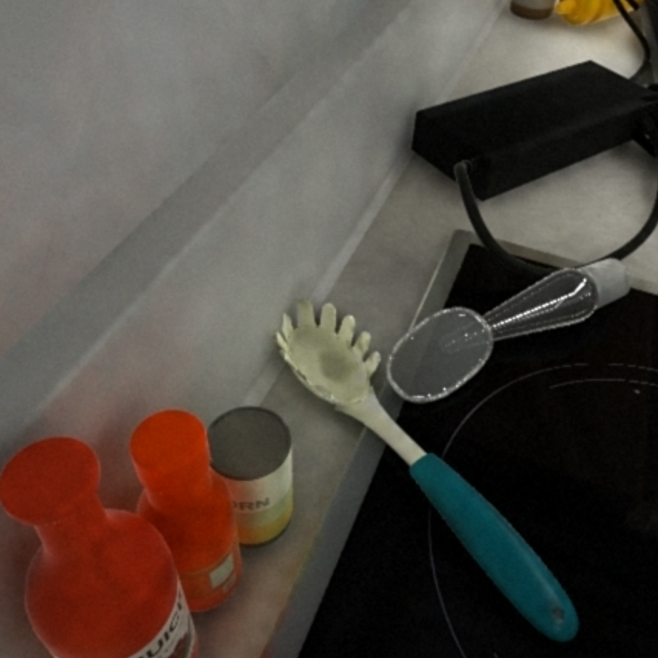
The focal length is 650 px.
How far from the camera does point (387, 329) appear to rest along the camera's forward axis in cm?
30.7

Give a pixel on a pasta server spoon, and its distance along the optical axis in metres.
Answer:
(305, 356), 0.290 metres

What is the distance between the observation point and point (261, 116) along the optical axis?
0.793 ft

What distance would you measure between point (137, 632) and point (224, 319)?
0.104 m

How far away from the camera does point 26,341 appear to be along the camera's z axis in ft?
0.531

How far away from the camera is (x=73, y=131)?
0.157 meters

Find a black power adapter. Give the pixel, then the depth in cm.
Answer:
(498, 134), 38.1 cm

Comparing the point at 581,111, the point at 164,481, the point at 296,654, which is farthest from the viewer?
the point at 581,111

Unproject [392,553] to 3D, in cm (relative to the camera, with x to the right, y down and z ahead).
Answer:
(2.2, 7.8, 22.6)

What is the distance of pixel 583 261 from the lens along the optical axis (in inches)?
13.65

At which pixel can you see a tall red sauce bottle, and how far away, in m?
(131, 611), 0.151 m

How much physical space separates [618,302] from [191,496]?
23.7 cm

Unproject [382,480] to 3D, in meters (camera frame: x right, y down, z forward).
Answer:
(0.021, 0.057, 0.246)

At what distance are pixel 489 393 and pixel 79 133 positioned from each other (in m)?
0.188

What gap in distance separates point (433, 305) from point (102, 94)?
0.620 feet

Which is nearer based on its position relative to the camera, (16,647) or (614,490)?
(16,647)

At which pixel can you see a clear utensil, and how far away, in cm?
[416,364], 27.2 cm

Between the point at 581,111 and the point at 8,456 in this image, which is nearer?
the point at 8,456

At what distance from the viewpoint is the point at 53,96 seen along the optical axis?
0.148 meters

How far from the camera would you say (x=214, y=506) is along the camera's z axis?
0.605 feet

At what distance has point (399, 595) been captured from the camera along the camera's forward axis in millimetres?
216
